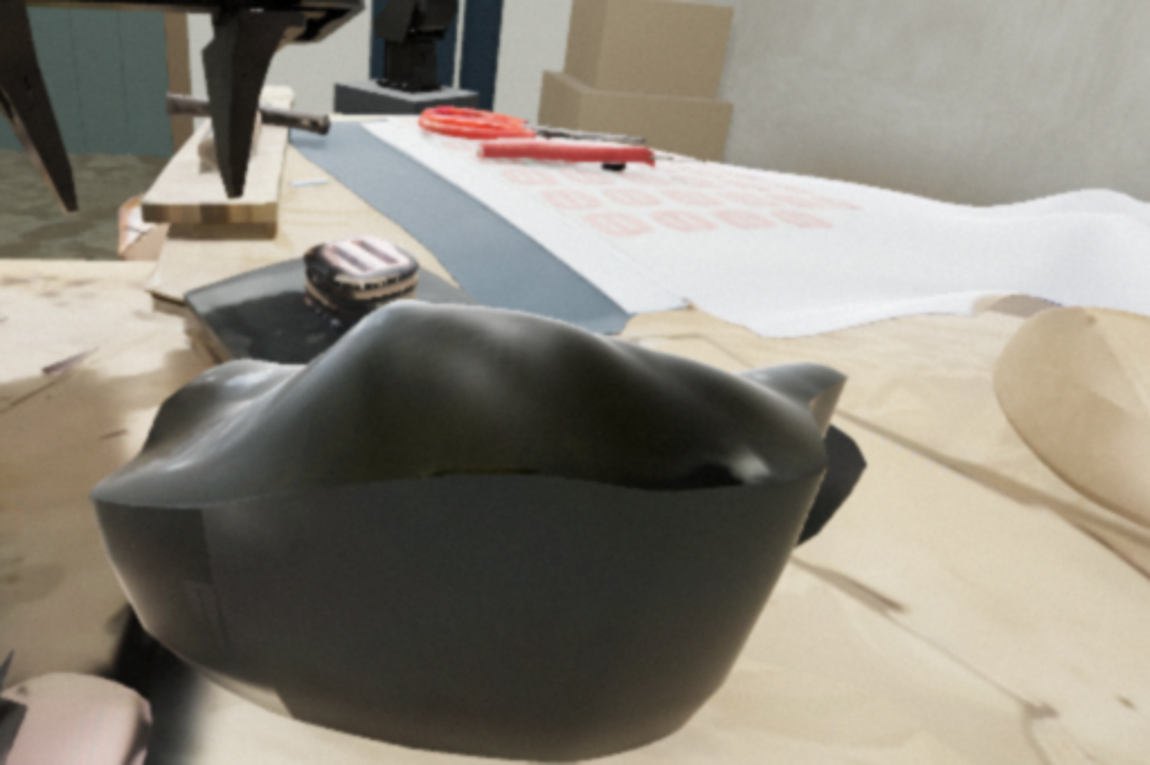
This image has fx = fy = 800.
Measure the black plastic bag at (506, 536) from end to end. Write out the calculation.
Actual span ≈ 14.7 cm
Edge pixels: (116, 470), (776, 583)
Apparent span = √((776 − 116)² + (583 − 470)²) = 670 px
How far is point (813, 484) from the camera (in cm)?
15.6
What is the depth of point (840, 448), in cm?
24.7
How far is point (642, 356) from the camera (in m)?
0.18
